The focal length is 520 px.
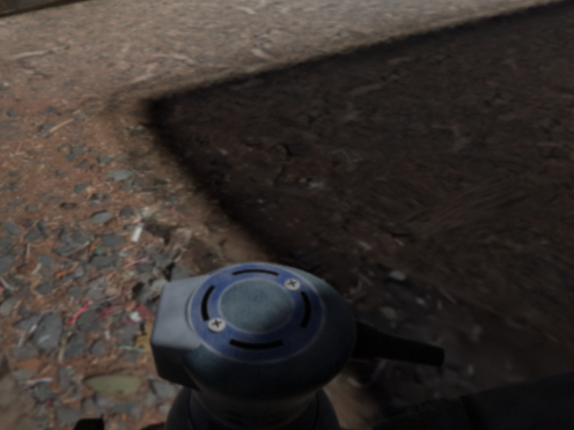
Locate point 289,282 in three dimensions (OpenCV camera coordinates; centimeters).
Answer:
(0.1, 2.9, 21.9)

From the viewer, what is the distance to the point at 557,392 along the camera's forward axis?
0.27 m

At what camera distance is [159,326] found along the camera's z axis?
20.2 centimetres

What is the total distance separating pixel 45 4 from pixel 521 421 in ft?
3.66

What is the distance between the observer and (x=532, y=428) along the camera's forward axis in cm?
25.6

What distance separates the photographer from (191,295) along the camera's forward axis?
0.704ft

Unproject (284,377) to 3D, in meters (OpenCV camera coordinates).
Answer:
(-0.001, 0.060, 0.188)

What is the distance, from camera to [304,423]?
230mm

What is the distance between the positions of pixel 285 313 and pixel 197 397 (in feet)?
0.19

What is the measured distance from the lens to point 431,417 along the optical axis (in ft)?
0.88

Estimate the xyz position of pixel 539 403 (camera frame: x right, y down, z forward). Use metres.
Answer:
(0.126, 0.095, 0.267)

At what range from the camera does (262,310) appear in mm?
206

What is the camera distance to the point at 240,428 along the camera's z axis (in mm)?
212

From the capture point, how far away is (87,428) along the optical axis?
5.39 inches
